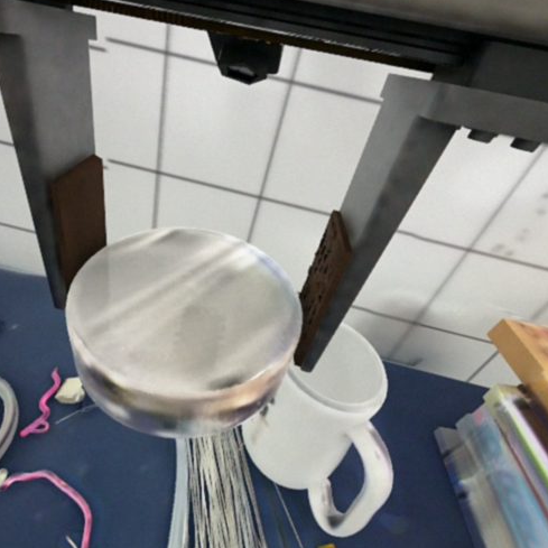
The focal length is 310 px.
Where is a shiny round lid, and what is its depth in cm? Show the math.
Location: (205, 346)
Edges: (68, 333), (300, 333)
Apparent size = 300 − 68 = 232 px
Real size ≈ 6.7 cm
Depth = focal length × real size ÷ apparent size = 310 × 6.7 ÷ 232 = 9.0 cm
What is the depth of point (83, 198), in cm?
9.9
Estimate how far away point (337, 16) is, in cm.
5.5
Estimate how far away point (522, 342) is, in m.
0.266
